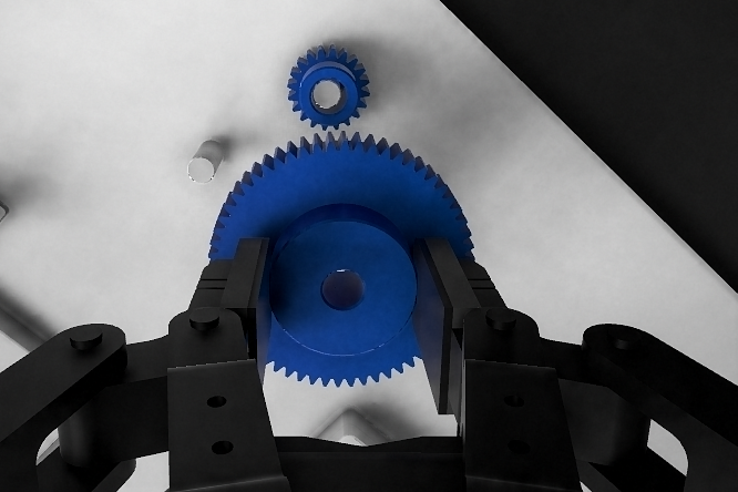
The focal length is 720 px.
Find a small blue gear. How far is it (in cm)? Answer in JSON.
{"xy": [351, 101], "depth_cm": 18.6}
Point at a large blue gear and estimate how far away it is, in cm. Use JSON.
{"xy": [361, 234], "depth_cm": 15.5}
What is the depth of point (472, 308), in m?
0.13
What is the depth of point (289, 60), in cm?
20.3
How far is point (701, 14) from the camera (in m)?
0.21
